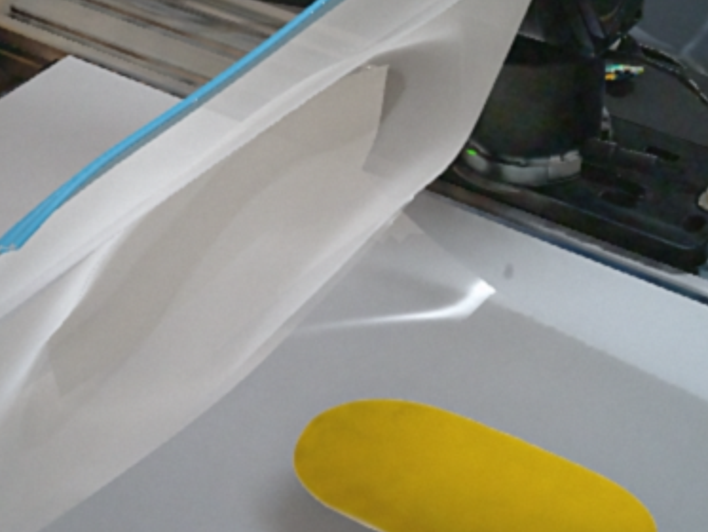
The yellow elongated produce @ (382, 460) lies at roughly 469 millimetres from the camera.
Seen from the camera, of the spot at (604, 196) and the spot at (29, 82) the further one is the spot at (29, 82).
In the depth comparison of the spot at (576, 38) and the spot at (617, 75), the closer one is the spot at (576, 38).
In this image, the depth of the spot at (691, 244) is roughly 590 millimetres.
The range from the camera to the spot at (665, 149) is 642 millimetres.
Along the camera's viewing axis, the spot at (42, 130) is 698 millimetres out.
From the yellow elongated produce @ (382, 460) to the spot at (617, 75) it is 295 millimetres.
